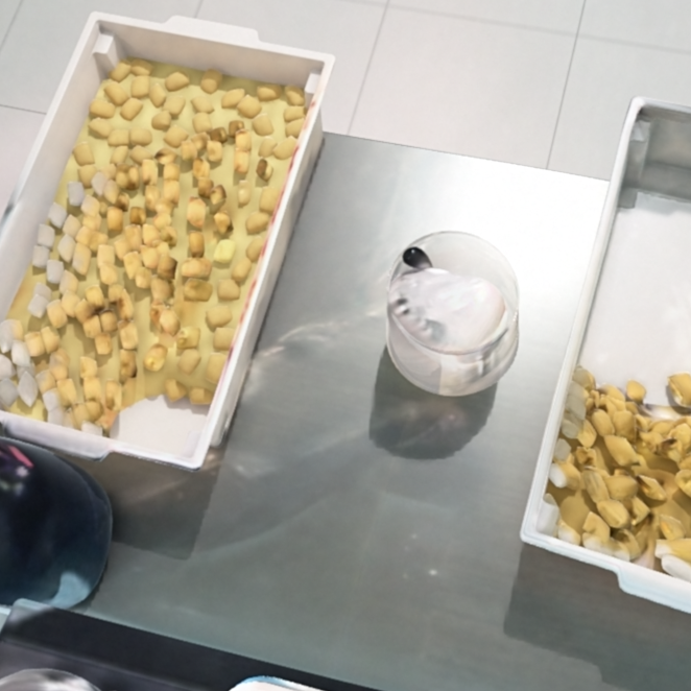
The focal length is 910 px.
<question>What's the depth of the point at x=279, y=433 in this frame? Tell me briefly.</question>
<answer>Approximately 98.7 cm.</answer>
<question>depth from camera for the golden-yellow food chunk at x=685, y=385
Tell me briefly.</question>
<answer>Looks like 93.4 cm.</answer>
<question>Checking: how far is the point at x=245, y=566 from my camera right now? Tell me briefly.</question>
<answer>The point at x=245, y=566 sits about 94.3 cm away.</answer>
<question>How far is the point at x=252, y=200 from the golden-yellow food chunk at x=685, y=385? Tell me briefly.</question>
<answer>50.3 cm or so.</answer>
<question>Tell me the distance between the camera and the point at x=481, y=562. Tell me briefly.</question>
<answer>About 91.9 cm.</answer>
<question>I'm checking: the point at x=242, y=136 further than 170 cm from the camera?</question>
<answer>no</answer>
<question>210 cm — is the point at x=252, y=200 closer than that to the camera?</question>
<answer>yes</answer>
